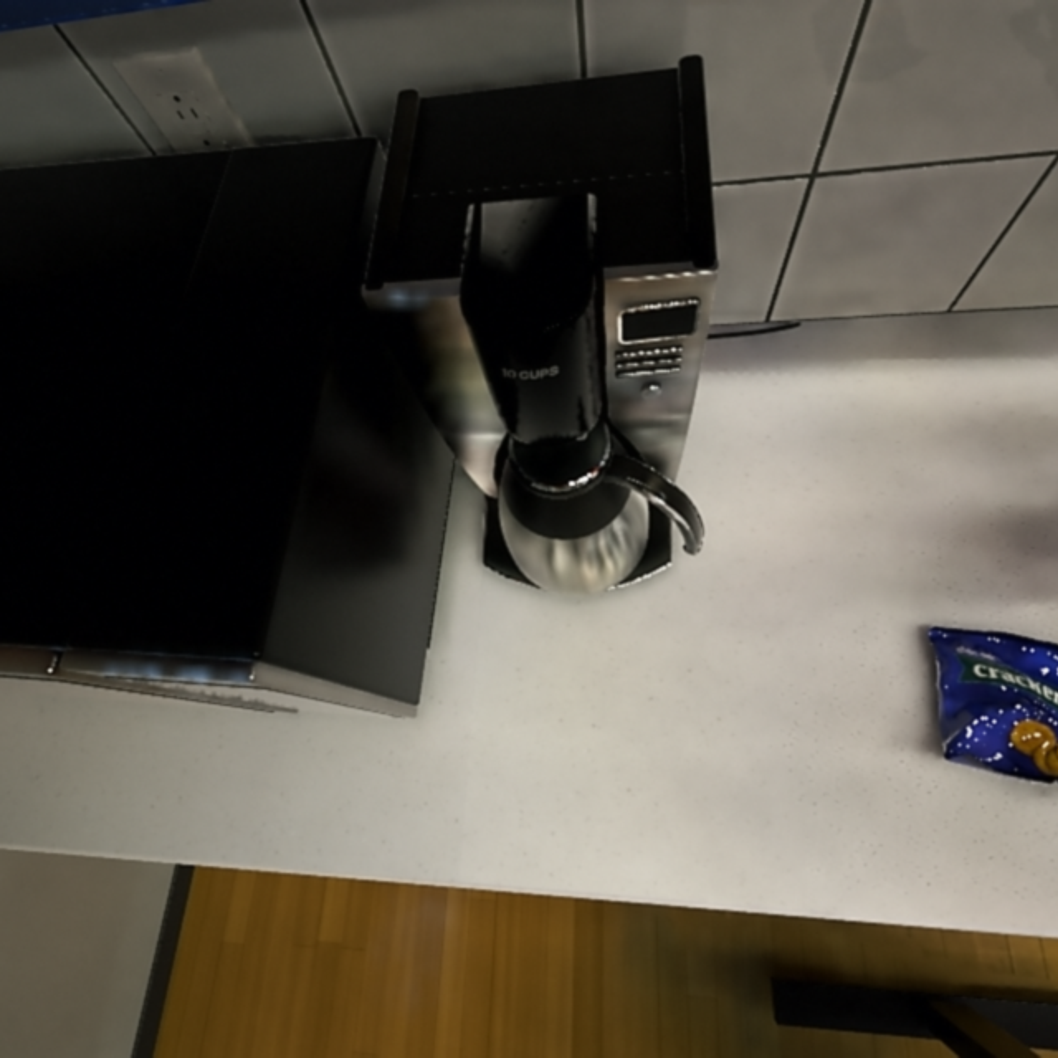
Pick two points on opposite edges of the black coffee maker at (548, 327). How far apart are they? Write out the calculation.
Physical size ~ 21.0 cm
Edges: (385, 340), (710, 316)
Apparent size = sqrt((710 - 385)**2 + (340 - 316)**2) = 326 px
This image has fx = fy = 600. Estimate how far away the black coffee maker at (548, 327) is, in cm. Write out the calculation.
Depth = focal length * physical size / apparent size = 600 * 21.0 / 326 = 38.7 cm
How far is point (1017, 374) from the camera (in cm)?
67.1
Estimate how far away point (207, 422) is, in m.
0.393
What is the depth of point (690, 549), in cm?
54.9
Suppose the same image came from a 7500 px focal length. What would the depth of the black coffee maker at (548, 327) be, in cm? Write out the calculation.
Depth = focal length * physical size / apparent size = 7500 * 21.0 / 326 = 483.1 cm
